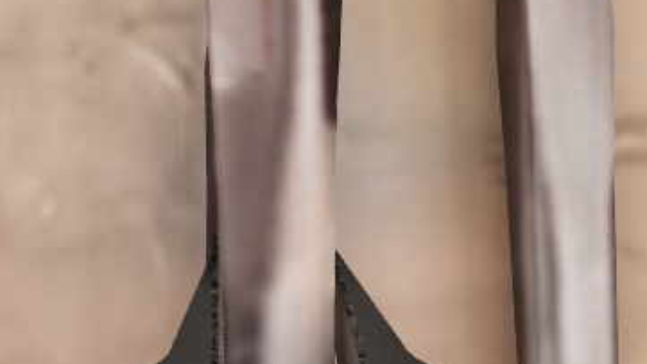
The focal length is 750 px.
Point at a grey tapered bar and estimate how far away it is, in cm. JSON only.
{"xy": [269, 138], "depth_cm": 10.9}
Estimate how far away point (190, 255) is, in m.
0.163
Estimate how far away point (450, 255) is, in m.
0.163
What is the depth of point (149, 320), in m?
0.160
